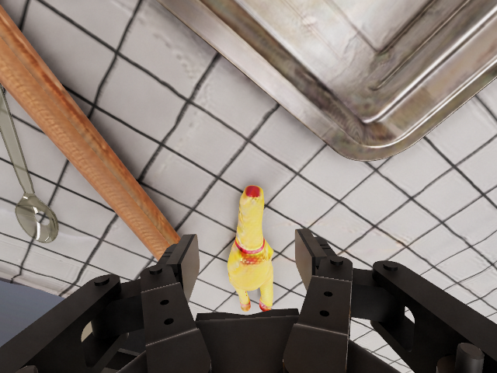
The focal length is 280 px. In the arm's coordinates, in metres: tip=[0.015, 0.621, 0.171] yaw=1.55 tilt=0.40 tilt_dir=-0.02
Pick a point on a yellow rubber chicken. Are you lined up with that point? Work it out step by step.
Yellow rubber chicken: pixel (252, 251)
Going straight down, the gripper lands at: (244, 176)
Offset right in the picture ~ 0.004 m
Offset up in the picture ~ -0.055 m
Picture right, in the arm's axes = (cos(yaw), sin(yaw)) = (cos(1.55), sin(1.55)) = (0.021, 1.000)
Picture up, in the arm's axes = (-sin(yaw), cos(yaw)) = (-1.000, 0.021)
Move = offset right * picture right + offset up * picture up = 0.004 * (0.021, 1.000) + (-0.055) * (-1.000, 0.021) = (0.055, 0.003) m
Target = tip + move = (0.015, 0.621) + (0.055, 0.003) = (0.070, 0.624) m
Distance to move = sqrt(0.055**2 + 0.003**2) = 0.055 m
Lined up (within 0.02 m)? 0.055 >= 0.02, so no
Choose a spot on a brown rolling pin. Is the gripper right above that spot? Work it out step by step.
Brown rolling pin: pixel (89, 151)
Going straight down, the gripper lands at: (244, 176)
Offset right in the picture ~ -0.095 m
Offset up in the picture ~ 0.038 m
Picture right, in the arm's axes = (cos(yaw), sin(yaw)) = (cos(1.55), sin(1.55)) = (0.021, 1.000)
Picture up, in the arm's axes = (-sin(yaw), cos(yaw)) = (-1.000, 0.021)
Move = offset right * picture right + offset up * picture up = -0.095 * (0.021, 1.000) + 0.038 * (-1.000, 0.021) = (-0.040, -0.094) m
Target = tip + move = (0.015, 0.621) + (-0.040, -0.094) = (-0.025, 0.527) m
Distance to move = sqrt((-0.040)**2 + (-0.094)**2) = 0.102 m
Lined up (within 0.02 m)? 0.102 >= 0.02, so no
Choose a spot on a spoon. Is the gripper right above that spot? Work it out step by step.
Spoon: pixel (7, 128)
Going straight down, the gripper lands at: (244, 176)
Offset right in the picture ~ -0.153 m
Offset up in the picture ~ 0.048 m
Picture right, in the arm's axes = (cos(yaw), sin(yaw)) = (cos(1.55), sin(1.55)) = (0.021, 1.000)
Picture up, in the arm's axes = (-sin(yaw), cos(yaw)) = (-1.000, 0.021)
Move = offset right * picture right + offset up * picture up = -0.153 * (0.021, 1.000) + 0.048 * (-1.000, 0.021) = (-0.051, -0.152) m
Target = tip + move = (0.015, 0.621) + (-0.051, -0.152) = (-0.036, 0.469) m
Distance to move = sqrt((-0.051)**2 + (-0.152)**2) = 0.160 m
Lined up (within 0.02 m)? 0.160 >= 0.02, so no
